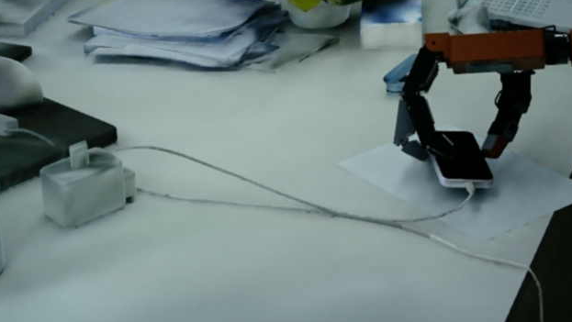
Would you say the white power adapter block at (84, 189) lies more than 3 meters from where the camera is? no
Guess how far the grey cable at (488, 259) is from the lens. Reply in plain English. It's roughly 1.9 meters from the lens.
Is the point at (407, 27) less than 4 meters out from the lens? yes
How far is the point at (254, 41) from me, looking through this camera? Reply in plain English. It's roughly 2.5 meters from the lens.
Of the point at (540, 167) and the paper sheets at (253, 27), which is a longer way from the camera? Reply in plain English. The paper sheets at (253, 27), I'd say.
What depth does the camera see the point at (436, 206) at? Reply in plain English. It's about 2.0 meters away.
